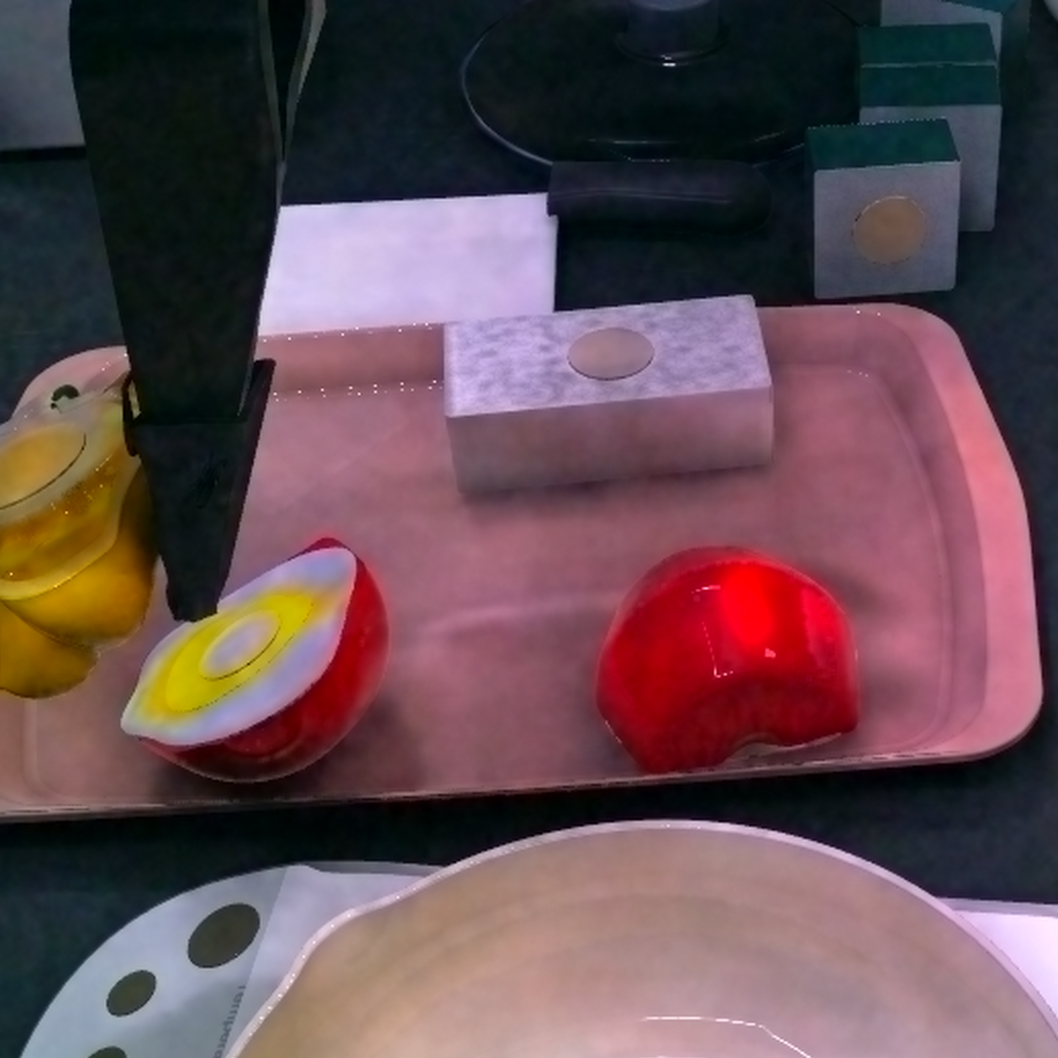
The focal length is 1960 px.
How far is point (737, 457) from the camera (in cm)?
43.8
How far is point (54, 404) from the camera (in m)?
0.274
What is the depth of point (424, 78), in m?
0.579
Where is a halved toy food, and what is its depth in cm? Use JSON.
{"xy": [322, 621], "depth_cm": 35.7}
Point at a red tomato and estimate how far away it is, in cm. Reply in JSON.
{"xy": [745, 647], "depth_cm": 36.5}
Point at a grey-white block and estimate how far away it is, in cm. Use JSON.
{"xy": [539, 420], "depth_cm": 42.4}
